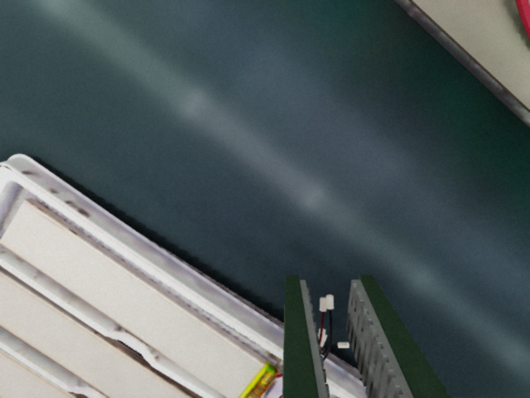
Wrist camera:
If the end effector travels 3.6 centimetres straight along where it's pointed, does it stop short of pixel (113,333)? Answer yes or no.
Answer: no
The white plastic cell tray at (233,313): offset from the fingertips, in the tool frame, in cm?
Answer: left: 3.5 centimetres, down: 1.5 centimetres, forward: 1.5 centimetres
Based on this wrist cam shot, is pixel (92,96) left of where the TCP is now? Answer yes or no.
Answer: yes
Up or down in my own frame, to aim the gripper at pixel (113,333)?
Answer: down
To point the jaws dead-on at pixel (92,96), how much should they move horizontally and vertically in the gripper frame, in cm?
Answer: left: 9.3 centimetres, up: 6.7 centimetres
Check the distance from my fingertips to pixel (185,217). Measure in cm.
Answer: about 7.2 centimetres
